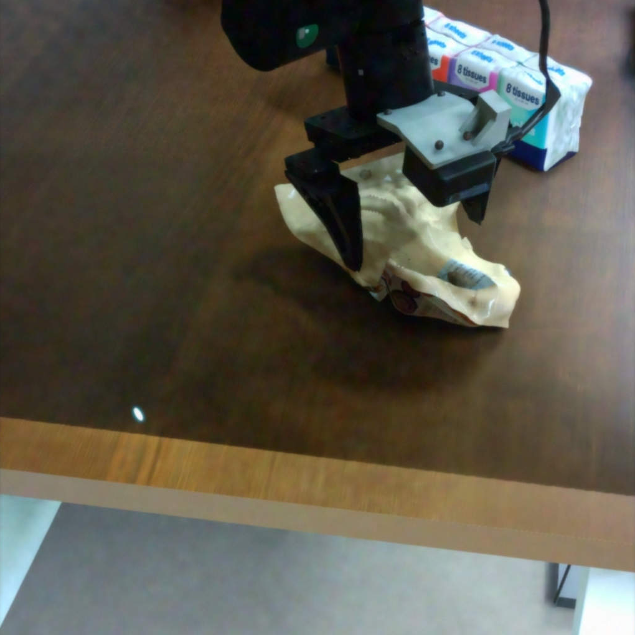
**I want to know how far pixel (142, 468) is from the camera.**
~68.8 centimetres.

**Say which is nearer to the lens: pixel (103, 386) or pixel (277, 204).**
Pixel (103, 386).

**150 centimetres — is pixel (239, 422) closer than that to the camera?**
Yes.

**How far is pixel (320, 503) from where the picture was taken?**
~65.9 centimetres.

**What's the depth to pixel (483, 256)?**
~82.3 centimetres.

